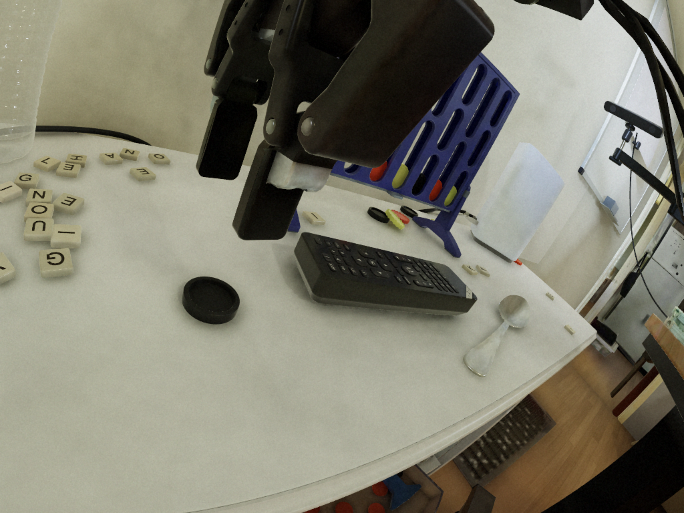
Q1. What is the direct line distance between the black remote control at x=397, y=274 and the spoon at x=518, y=304 in millimeters? Return JSON.
A1. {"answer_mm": 213}

Q2. Depth check: which is nearer the camera, the point at x=425, y=446 or the spoon at x=518, y=304? Return JSON.
A2. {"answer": "point at x=425, y=446"}

Q3. Depth to the black disc at x=202, y=302, please. [millimeters] Return JSON.
A3. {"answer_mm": 165}

Q4. Is the camera more than 350 mm away from the white router at x=494, y=227? Return JSON.
A4. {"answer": true}

Q5. Say how far the black disc at x=202, y=302 is from the white router at x=494, y=227. [millimeters] Return JSON.
A5. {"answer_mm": 552}

